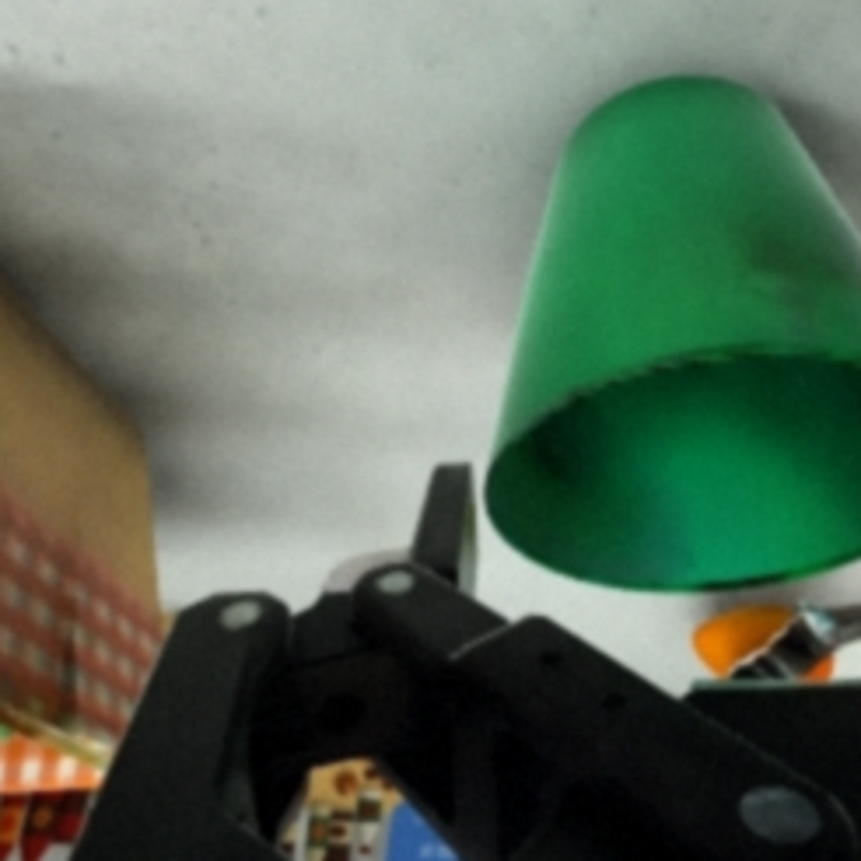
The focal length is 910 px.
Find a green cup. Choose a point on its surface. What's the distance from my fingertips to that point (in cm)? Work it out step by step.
Where the fingertips would meet: pixel (704, 475), depth ~ 17.3 cm
Green cup: pixel (666, 393), depth ~ 20.3 cm
Ahead = object depth - fingertip depth = 20.3 - 17.3 = 3.0 cm
Right of the fingertips ~ -0.2 cm
Down from the fingertips ~ -1.6 cm
Distance = sqrt(ahead**2 + right**2 + down**2) = sqrt(3.0**2 + (-0.2)**2 + (-1.6)**2) = 3.4 cm
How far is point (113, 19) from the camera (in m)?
0.167
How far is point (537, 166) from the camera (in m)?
0.196
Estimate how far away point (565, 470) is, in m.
0.185
